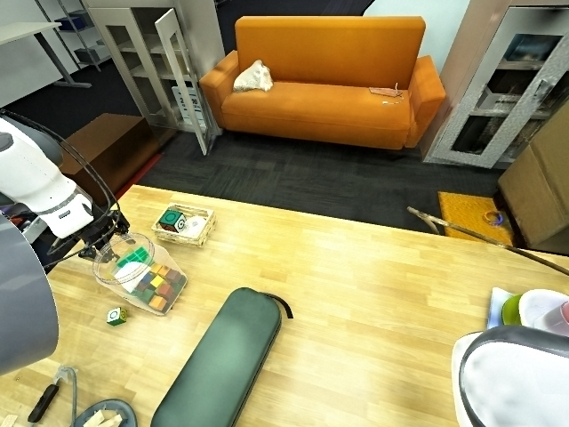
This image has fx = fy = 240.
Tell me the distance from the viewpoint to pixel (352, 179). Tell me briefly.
Measured from the camera, pixel (352, 179) is 195.3 centimeters away.
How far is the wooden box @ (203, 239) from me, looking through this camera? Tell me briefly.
Relative to the camera, the wooden box @ (203, 239) sits at a depth of 72.5 centimeters.
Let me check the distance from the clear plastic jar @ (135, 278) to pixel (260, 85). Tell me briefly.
Taking depth into account, the clear plastic jar @ (135, 278) and pixel (260, 85) are 210.0 centimeters apart.
